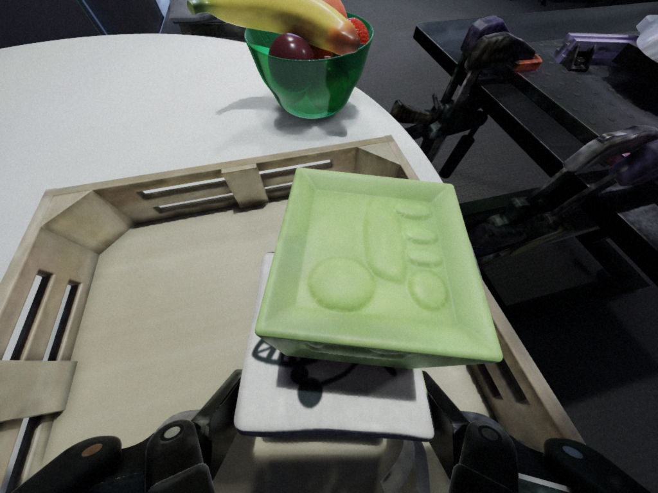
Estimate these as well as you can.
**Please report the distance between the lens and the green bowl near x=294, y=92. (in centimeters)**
25.2

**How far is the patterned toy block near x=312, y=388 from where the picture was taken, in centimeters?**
8.6

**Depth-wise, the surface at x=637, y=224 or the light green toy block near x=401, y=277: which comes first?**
light green toy block near x=401, y=277

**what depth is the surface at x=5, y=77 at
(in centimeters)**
35.9

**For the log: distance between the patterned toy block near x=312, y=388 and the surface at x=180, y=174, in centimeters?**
19.3

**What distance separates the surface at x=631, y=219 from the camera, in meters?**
0.190

